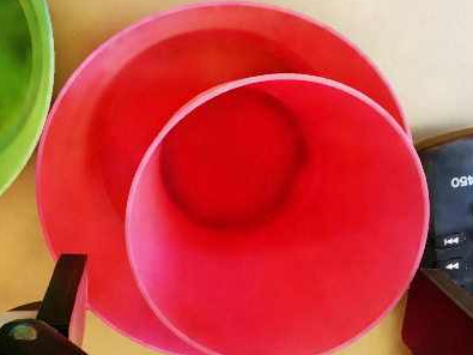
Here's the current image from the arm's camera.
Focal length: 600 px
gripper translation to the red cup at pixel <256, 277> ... Right: 1.0 cm, down: 1.4 cm, forward: 2.5 cm.
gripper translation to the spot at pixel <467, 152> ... Right: 8.7 cm, up: 2.3 cm, forward: 4.7 cm.
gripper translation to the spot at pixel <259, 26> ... Right: 1.2 cm, up: 6.6 cm, forward: 5.0 cm.
